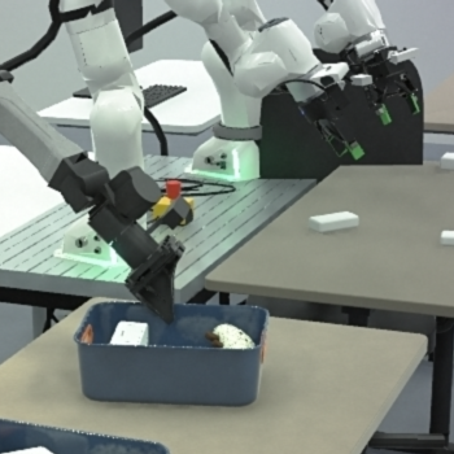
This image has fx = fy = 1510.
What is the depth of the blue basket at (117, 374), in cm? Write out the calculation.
Real size ≈ 27.3 cm
Edge pixels: (76, 351), (264, 357)
Apparent size = √((264 − 76)² + (357 − 351)²) = 188 px
Depth = focal length × real size / apparent size = 1510 × 27.3 / 188 = 219.3 cm
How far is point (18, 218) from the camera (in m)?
3.818
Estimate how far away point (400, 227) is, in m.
3.441
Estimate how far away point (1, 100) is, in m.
2.362
